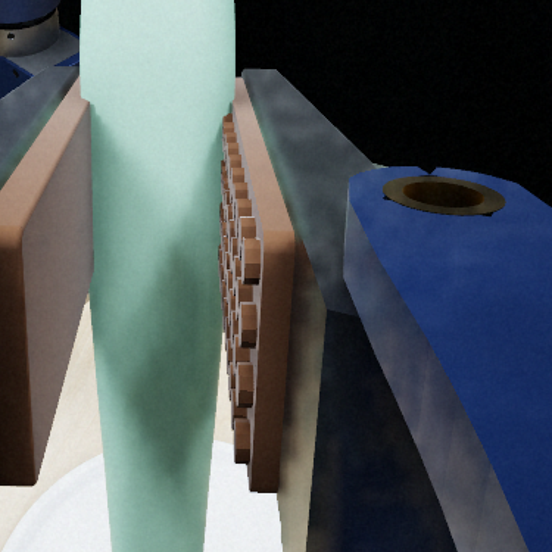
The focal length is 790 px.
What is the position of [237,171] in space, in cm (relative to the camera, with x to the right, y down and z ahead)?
(-0.3, -0.9, 6.7)

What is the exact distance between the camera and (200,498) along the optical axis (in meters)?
0.104

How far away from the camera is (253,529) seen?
464 mm

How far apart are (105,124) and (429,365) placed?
0.063 metres

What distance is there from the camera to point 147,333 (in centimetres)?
9.3

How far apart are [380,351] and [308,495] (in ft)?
0.047

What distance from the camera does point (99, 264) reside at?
3.52 inches

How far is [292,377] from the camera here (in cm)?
5.1

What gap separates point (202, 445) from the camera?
10.0 centimetres

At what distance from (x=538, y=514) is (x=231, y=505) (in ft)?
1.539

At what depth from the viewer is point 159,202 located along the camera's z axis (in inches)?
3.40

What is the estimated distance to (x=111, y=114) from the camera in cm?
8.2

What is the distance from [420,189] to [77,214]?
0.041m

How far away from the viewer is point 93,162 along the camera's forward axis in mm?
85

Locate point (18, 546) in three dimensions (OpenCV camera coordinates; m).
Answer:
(-0.142, 0.149, 0.436)

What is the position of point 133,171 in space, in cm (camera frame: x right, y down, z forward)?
(-1.6, -1.1, 8.5)
